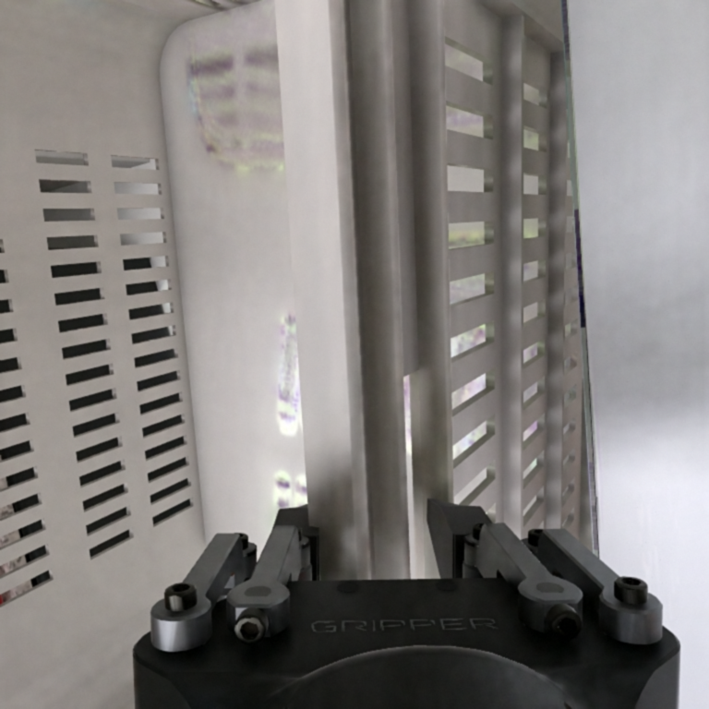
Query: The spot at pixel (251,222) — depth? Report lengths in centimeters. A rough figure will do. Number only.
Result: 53
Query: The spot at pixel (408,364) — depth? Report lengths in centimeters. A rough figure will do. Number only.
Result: 21
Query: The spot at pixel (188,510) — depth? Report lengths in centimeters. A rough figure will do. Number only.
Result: 61
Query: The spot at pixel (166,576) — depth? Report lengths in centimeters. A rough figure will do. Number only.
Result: 60
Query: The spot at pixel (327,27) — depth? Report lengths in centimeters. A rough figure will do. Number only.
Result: 15
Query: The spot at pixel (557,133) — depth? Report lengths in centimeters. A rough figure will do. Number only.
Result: 33
